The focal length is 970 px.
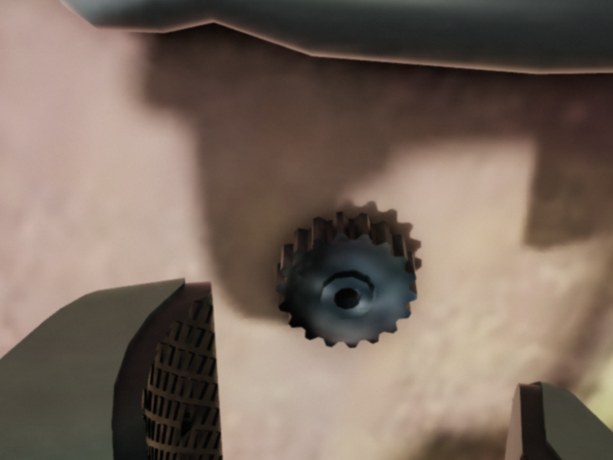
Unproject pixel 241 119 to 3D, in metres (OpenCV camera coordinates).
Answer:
(-0.009, -0.016, 0.137)

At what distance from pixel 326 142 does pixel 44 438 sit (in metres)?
0.075

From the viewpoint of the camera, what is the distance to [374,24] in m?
0.108

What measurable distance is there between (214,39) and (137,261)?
0.038 meters

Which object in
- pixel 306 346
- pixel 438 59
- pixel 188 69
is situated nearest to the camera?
pixel 438 59

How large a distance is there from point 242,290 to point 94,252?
0.93 inches

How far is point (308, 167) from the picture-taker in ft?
0.462

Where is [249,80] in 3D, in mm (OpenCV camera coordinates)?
(-8, -21, 134)

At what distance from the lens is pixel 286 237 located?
0.483ft

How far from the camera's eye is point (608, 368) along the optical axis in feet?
0.525

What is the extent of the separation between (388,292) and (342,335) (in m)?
0.011

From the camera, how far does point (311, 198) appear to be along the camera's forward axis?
5.65 inches

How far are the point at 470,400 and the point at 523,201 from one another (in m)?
0.040

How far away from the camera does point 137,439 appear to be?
2.88 inches

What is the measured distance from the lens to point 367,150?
13.9 centimetres

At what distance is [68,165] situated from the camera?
14.1cm

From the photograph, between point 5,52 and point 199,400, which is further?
point 5,52

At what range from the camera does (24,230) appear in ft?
0.482

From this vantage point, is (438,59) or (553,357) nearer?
(438,59)

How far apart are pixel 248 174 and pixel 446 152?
29 mm

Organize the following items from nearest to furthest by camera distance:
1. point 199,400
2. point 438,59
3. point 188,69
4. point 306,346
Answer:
point 199,400 < point 438,59 < point 188,69 < point 306,346

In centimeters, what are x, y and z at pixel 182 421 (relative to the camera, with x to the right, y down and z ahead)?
(-1.1, 1.7, 8.8)
